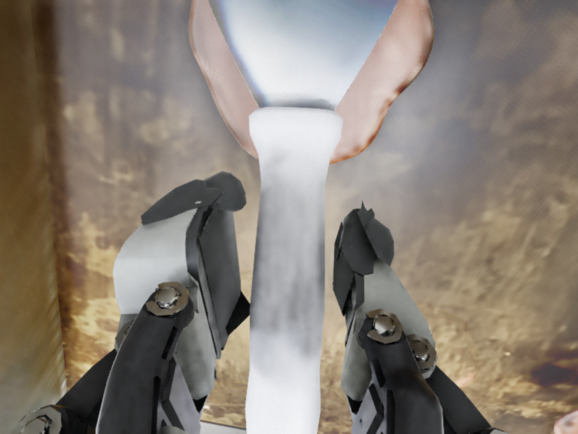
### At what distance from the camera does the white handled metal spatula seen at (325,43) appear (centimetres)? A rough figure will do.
~13 cm

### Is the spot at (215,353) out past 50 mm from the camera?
Yes

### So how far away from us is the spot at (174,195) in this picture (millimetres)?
~92 mm

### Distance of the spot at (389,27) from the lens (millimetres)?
~171 mm

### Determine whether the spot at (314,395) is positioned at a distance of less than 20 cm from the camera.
Yes

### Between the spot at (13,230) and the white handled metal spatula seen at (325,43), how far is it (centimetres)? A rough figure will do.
~21 cm

